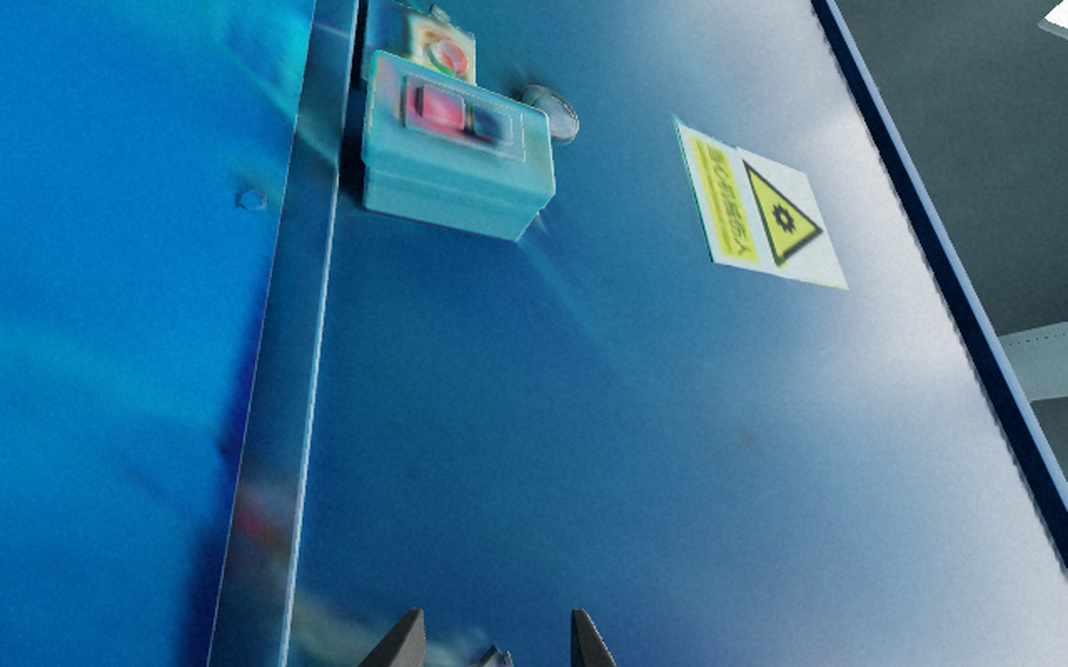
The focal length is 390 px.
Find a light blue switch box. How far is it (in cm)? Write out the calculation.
Location: (423, 169)
Opposite edges: (364, 130), (553, 166)
Apparent size = sqrt((553 - 364)**2 + (166 - 130)**2) = 192 px
True size ~ 9.4 cm
Depth = focal length * true size / apparent size = 390 * 9.4 / 192 = 19.1 cm
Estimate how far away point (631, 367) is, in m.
0.257
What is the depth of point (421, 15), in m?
0.268
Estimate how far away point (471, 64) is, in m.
0.273
